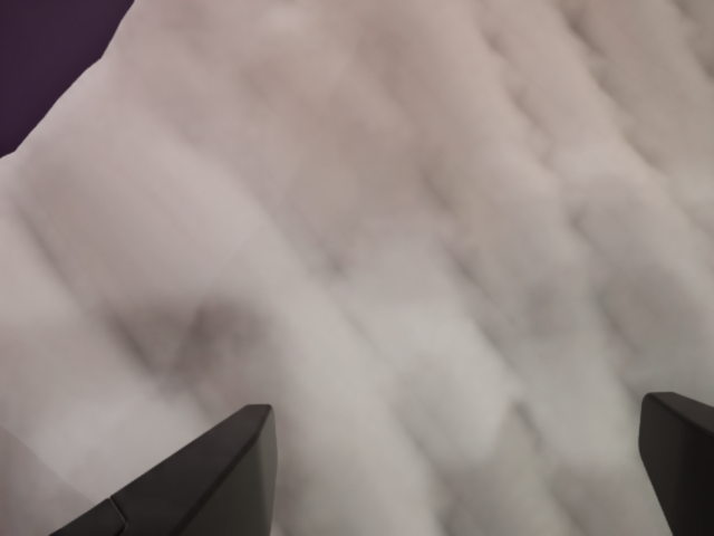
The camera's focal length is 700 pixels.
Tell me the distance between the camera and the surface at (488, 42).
Looking through the camera, the surface at (488, 42) is about 160 mm away.
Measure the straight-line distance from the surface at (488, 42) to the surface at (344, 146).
The Euclidean distance from the surface at (488, 42) to the surface at (344, 146) measures 41 mm.
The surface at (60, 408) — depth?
From the viewpoint of this photo, the surface at (60, 408) is 145 mm away.
